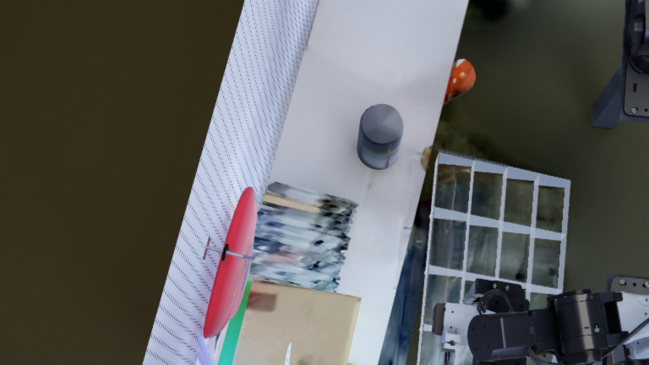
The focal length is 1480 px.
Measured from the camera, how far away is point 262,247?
2270 mm

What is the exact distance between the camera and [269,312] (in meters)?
2.119

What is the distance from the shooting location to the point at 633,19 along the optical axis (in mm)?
2262

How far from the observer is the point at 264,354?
2110 mm

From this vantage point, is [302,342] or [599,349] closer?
[599,349]

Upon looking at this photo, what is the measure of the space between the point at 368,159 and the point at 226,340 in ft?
1.186

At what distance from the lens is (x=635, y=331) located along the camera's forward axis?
5.759 ft

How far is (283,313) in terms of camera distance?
6.955 feet

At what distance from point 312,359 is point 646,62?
710mm

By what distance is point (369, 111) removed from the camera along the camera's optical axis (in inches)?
86.27

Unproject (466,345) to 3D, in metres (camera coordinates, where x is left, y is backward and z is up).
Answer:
(-0.180, -1.872, -0.206)

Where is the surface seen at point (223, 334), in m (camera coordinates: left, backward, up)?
(0.147, -2.154, -0.221)

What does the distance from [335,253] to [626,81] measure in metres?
0.546

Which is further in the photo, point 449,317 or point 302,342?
point 302,342

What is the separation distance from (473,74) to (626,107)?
0.421 meters

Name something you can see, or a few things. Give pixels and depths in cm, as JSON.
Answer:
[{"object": "red bag", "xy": [243, 215], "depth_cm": 186.7}, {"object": "dark cylinder", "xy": [385, 144], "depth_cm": 218.7}]

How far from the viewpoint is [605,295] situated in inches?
69.52

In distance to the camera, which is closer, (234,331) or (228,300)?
(228,300)
